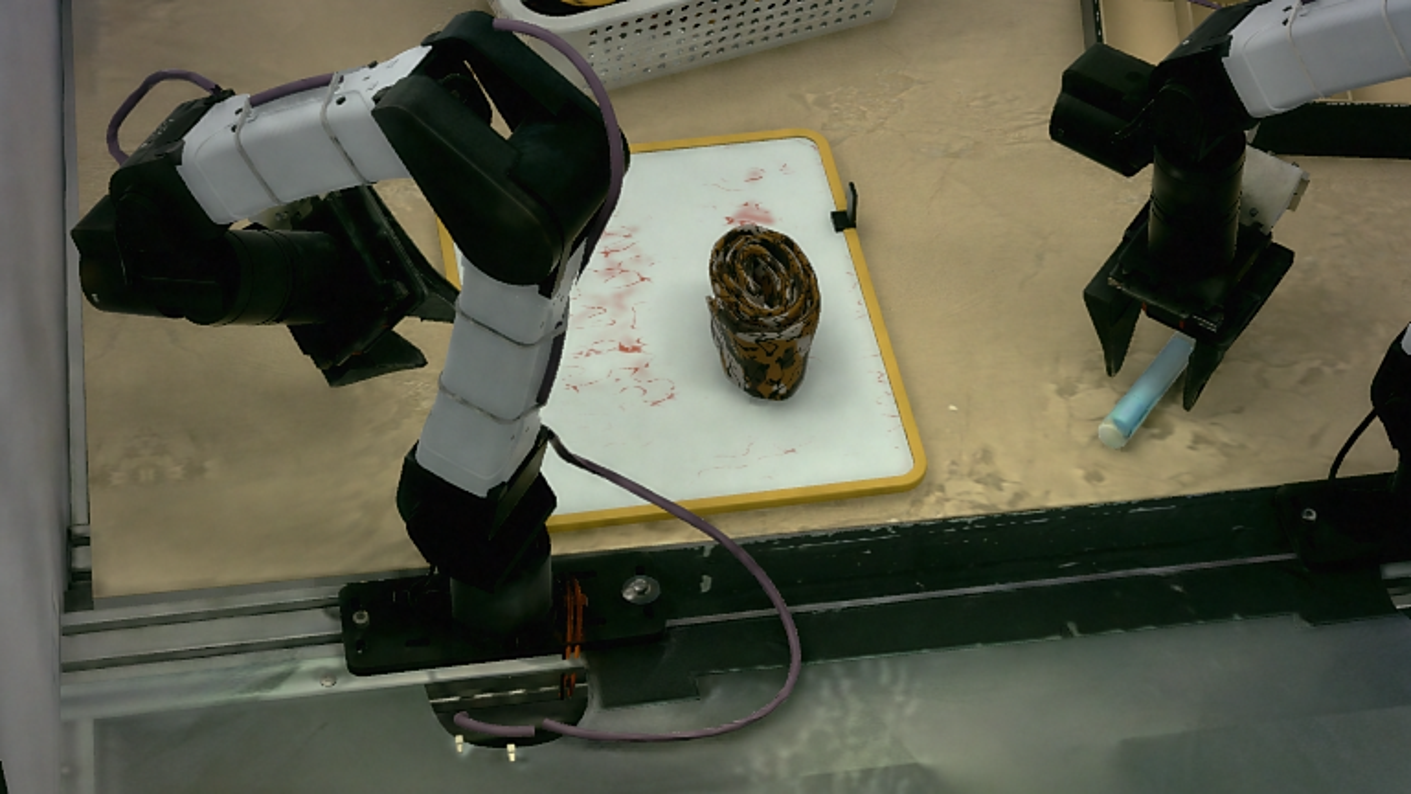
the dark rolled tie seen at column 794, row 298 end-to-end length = 0.11 metres
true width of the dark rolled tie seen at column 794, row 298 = 0.07 metres
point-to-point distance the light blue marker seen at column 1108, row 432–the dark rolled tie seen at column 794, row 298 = 0.23 metres
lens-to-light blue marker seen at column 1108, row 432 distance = 2.05 metres
